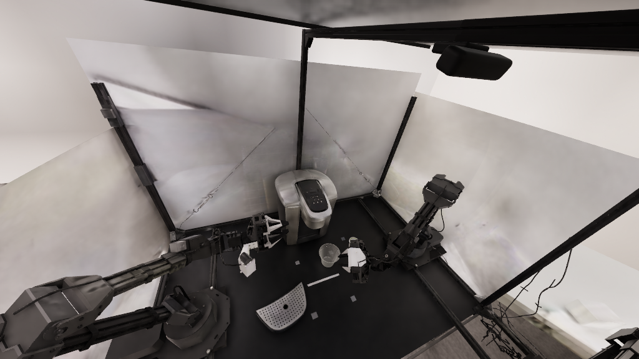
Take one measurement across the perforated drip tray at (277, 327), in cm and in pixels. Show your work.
Real size ≈ 9.2 cm
Edge pixels: (280, 298), (294, 321)
Size in the image = √((294 − 280)² + (321 − 298)²) = 27 px
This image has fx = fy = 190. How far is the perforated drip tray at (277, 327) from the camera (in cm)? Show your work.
Depth = focal length × real size ÷ size in the image = 190 × 9.2 ÷ 27 = 64.7 cm
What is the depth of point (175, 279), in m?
0.734
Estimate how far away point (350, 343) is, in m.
0.633
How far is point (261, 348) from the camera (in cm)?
59.9
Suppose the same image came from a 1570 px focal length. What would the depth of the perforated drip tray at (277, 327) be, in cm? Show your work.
Depth = focal length × real size ÷ size in the image = 1570 × 9.2 ÷ 27 = 535.0 cm
